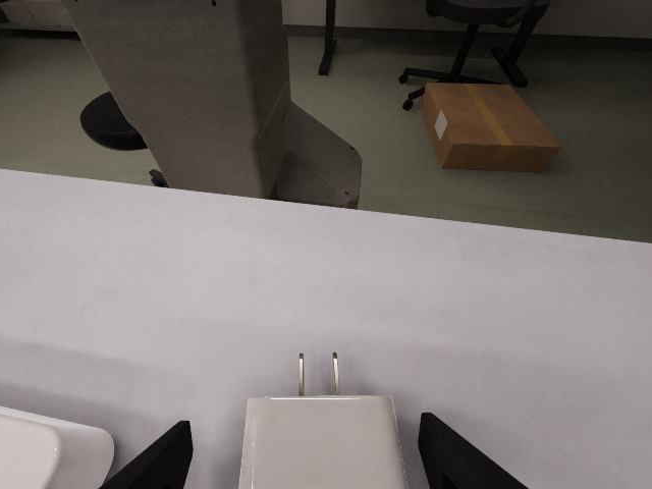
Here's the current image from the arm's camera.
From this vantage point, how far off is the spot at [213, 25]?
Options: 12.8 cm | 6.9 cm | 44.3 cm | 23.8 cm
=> 23.8 cm
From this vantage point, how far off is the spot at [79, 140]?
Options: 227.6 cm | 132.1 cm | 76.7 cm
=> 132.1 cm
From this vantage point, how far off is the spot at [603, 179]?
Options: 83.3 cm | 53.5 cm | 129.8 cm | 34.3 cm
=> 129.8 cm
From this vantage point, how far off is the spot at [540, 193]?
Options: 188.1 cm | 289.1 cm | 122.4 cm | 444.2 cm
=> 122.4 cm
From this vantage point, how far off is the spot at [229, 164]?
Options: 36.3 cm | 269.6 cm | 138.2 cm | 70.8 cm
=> 36.3 cm
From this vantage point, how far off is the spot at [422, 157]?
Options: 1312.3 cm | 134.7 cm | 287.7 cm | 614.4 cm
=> 134.7 cm
